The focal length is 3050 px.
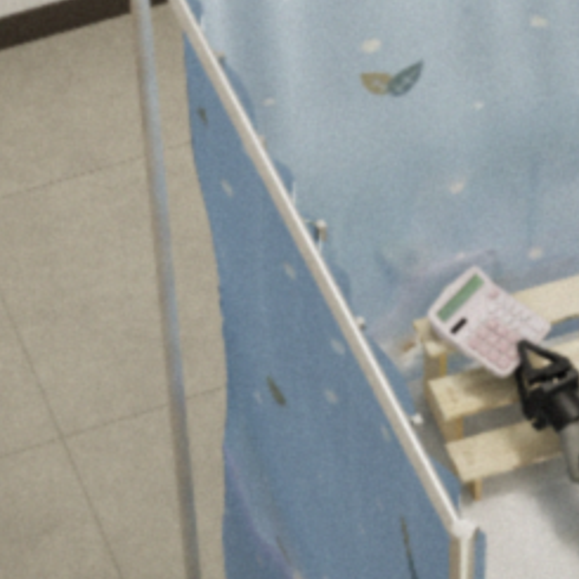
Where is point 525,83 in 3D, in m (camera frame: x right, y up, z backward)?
(0.325, 0.282, -4.194)

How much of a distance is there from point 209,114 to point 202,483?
167.1 centimetres

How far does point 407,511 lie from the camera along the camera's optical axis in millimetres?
3486

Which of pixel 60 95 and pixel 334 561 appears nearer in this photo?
pixel 334 561

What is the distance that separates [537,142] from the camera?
4285 mm

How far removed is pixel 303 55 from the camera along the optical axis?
157.76 inches

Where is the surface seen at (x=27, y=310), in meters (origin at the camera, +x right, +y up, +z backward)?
(-0.486, -0.040, -5.649)

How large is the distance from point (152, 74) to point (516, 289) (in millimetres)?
782

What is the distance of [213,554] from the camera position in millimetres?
5271

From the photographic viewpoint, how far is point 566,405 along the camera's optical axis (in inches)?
168.06

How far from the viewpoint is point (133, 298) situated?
566.0cm

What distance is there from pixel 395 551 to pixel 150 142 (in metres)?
0.752

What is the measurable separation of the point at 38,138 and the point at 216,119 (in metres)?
2.200

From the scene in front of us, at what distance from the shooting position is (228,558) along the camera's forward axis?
4682mm

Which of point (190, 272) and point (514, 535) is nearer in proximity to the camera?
point (514, 535)

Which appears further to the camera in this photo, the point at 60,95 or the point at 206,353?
the point at 60,95

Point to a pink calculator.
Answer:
(492, 322)

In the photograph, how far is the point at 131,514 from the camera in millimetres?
5333
